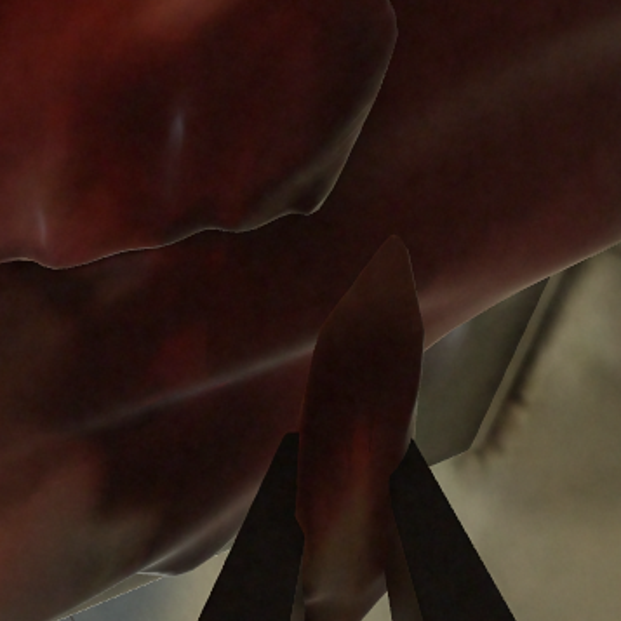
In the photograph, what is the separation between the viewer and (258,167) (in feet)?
0.323

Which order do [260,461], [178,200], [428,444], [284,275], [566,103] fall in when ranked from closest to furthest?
[178,200], [284,275], [260,461], [566,103], [428,444]

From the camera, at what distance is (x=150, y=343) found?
12.6 centimetres

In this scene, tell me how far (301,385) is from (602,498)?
0.621 ft

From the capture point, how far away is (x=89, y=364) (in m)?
0.123

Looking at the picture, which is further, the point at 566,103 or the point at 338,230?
the point at 566,103

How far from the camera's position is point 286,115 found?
0.099m

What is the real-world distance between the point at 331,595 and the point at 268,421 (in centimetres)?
6.5

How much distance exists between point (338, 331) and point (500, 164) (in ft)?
0.282

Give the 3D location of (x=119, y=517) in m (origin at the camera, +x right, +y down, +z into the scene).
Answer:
(-0.037, 0.040, 0.143)

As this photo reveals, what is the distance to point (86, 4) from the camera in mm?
79

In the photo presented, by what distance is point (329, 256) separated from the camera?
0.471ft

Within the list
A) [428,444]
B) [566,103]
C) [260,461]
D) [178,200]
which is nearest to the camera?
[178,200]

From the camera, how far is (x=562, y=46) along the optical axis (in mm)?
165

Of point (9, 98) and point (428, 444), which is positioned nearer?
point (9, 98)

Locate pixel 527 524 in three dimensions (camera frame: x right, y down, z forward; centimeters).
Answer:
(9.9, 9.7, 33.1)

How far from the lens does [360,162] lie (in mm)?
138

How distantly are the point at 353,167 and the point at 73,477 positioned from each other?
8.0 cm

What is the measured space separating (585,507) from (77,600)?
0.770ft

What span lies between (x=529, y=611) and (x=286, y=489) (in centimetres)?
28.2

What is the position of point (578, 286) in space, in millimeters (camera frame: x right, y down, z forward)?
(110, -10, 298)

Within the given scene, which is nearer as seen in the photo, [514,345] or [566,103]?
[566,103]

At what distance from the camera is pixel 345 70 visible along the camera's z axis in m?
0.104
